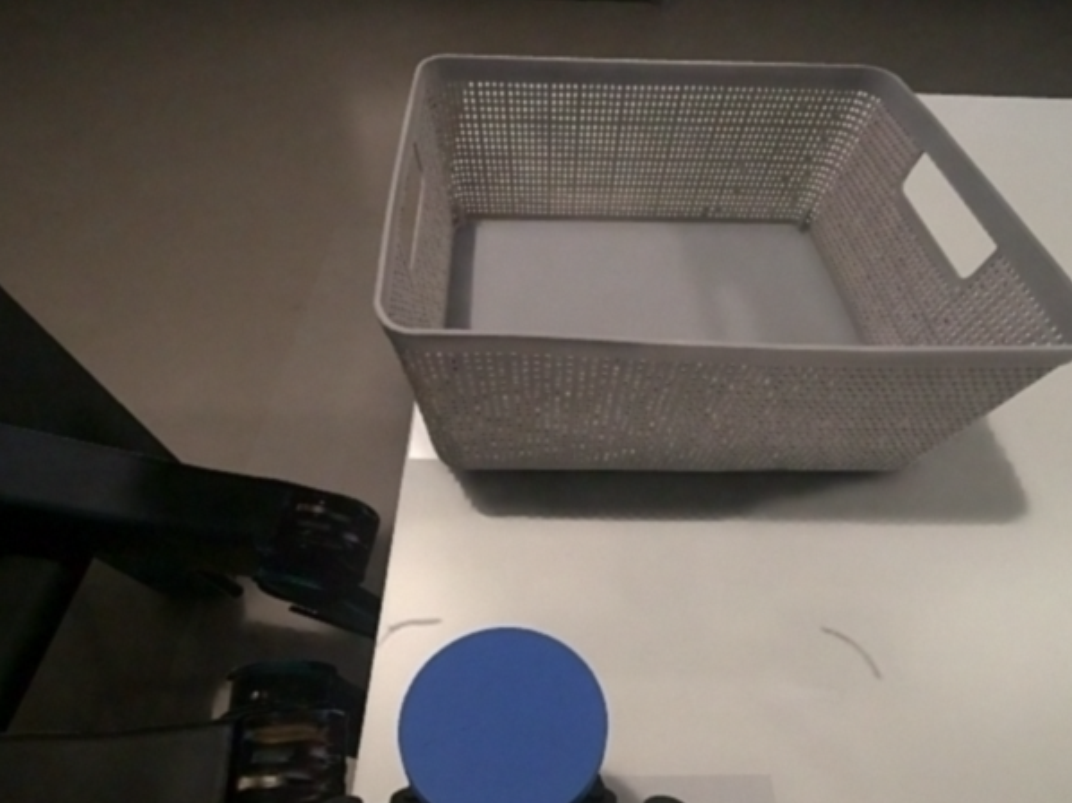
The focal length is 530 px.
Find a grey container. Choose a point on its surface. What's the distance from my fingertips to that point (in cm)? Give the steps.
Where the fingertips would meet: pixel (509, 770), depth ≈ 18.5 cm
Grey container: pixel (771, 294), depth ≈ 43.1 cm
Forward = object depth − fingertip depth = 43.1 − 18.5 = 24.6 cm
Right of the fingertips ≈ 20.4 cm
Down from the fingertips ≈ -23.9 cm
Total distance = √(forward² + right² + down²) = √(24.6² + 20.4² + (-23.9)²) = 39.9 cm
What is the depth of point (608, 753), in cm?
26.0
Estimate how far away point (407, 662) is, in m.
0.280
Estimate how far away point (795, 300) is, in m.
0.429
